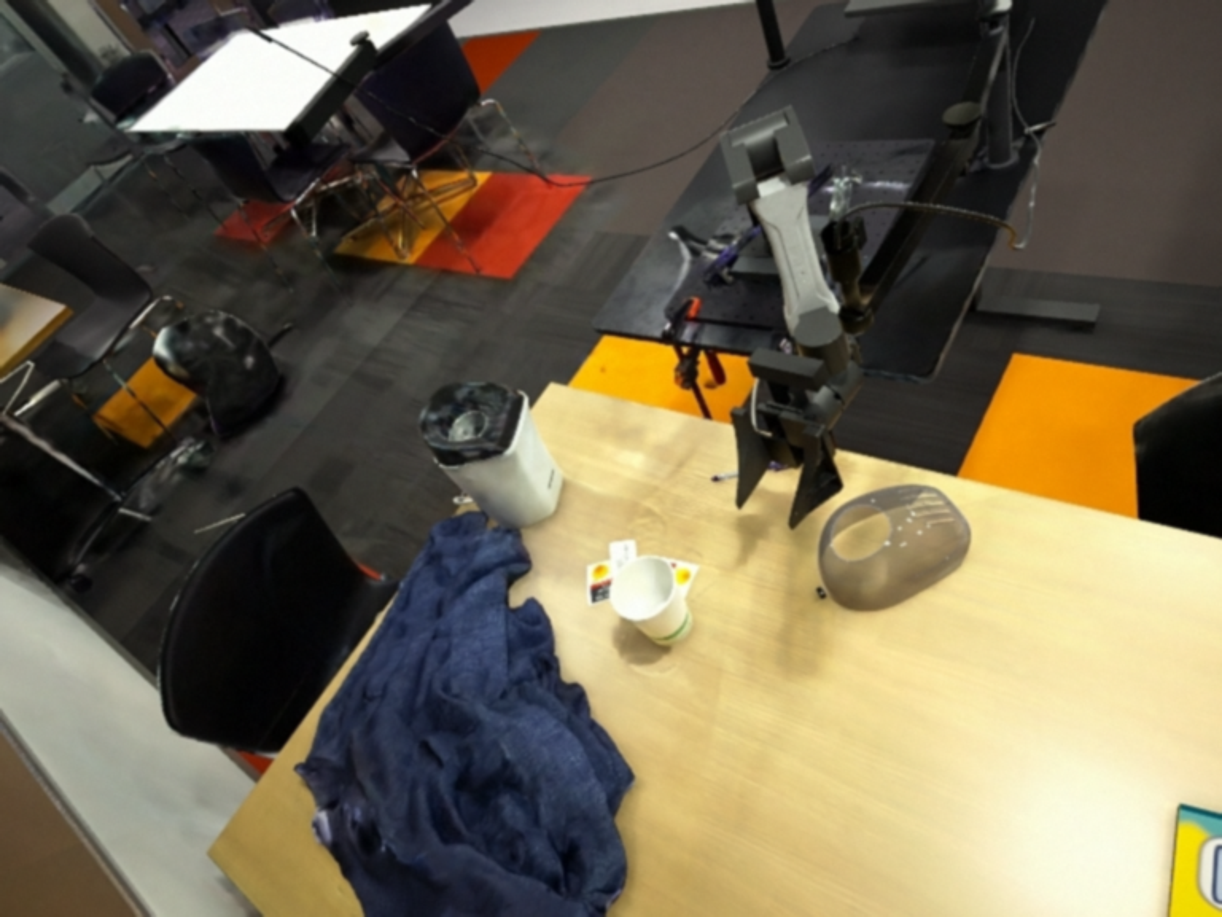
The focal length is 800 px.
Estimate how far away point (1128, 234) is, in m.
2.110
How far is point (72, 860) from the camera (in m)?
0.924
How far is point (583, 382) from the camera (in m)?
2.578
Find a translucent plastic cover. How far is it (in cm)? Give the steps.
Position in the image: (928, 561)
Edge pixels: (820, 579), (959, 509)
Size in pixels = sqrt((959 - 820)^2 + (579 - 509)^2) = 156 px
Real size ≈ 18.4 cm
Distance = focal length * real size / size in pixels = 800 * 18.4 / 156 = 94.4 cm
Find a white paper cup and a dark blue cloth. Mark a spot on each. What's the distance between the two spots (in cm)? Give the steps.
White paper cup: at (667, 608), depth ≈ 98.3 cm
Dark blue cloth: at (408, 793), depth ≈ 98.5 cm
Difference in the image plane ≈ 39.2 cm
Depth difference = 98.5 - 98.3 = 0.2 cm
Distance = sqrt(difference in the image plane^2 + depth difference^2) = sqrt(39.2^2 + 0.2^2) = 39.2 cm
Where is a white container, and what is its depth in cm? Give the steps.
Position in the image: (519, 475)
Edge pixels: (456, 382), (528, 526)
Size in pixels = sqrt((528 - 456)^2 + (526 - 382)^2) = 161 px
Real size ≈ 25.2 cm
Distance = focal length * real size / size in pixels = 800 * 25.2 / 161 = 125.2 cm
